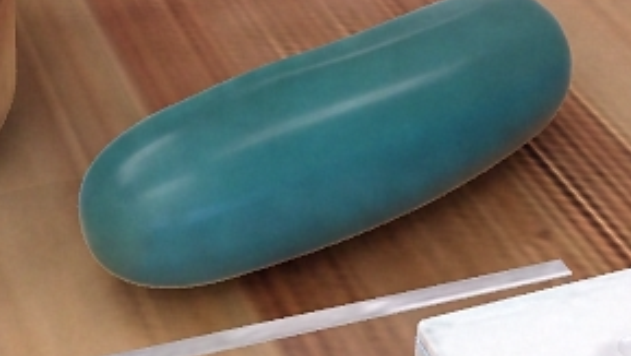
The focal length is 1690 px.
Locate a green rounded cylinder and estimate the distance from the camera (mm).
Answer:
(455, 60), 209 mm

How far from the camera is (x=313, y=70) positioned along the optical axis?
20.2 cm

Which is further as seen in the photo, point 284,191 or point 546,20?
point 546,20

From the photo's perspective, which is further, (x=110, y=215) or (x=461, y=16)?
(x=461, y=16)

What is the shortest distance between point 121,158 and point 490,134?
0.05 metres

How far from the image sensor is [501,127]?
0.701 ft

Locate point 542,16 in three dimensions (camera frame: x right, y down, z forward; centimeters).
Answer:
(3.0, -2.1, 22.3)

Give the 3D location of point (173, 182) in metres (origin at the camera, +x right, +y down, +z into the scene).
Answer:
(-0.016, 0.000, 0.191)

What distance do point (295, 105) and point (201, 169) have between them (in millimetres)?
14

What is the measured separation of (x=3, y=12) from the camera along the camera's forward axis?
22.4cm

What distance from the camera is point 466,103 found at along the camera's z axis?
0.21 meters

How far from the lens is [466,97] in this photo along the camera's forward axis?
208 millimetres

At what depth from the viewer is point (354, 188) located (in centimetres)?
20.0

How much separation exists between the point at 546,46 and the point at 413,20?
0.02 m

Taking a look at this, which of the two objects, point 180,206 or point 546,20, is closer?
point 180,206

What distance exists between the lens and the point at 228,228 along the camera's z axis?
0.19 m

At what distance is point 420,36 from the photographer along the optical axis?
8.27 inches
